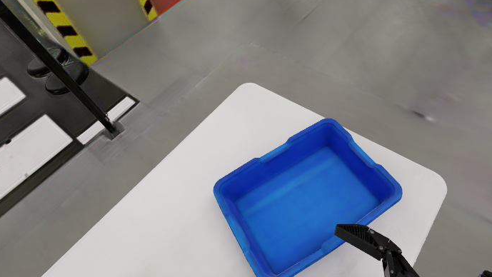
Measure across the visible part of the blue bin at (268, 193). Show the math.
Physical size ≈ 31.9 cm
Edges: (236, 240), (370, 157)
Size in the image = √((370 − 236)² + (240 − 157)²) = 158 px
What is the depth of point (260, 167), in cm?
68.0
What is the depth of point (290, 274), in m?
0.519
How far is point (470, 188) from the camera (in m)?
1.380
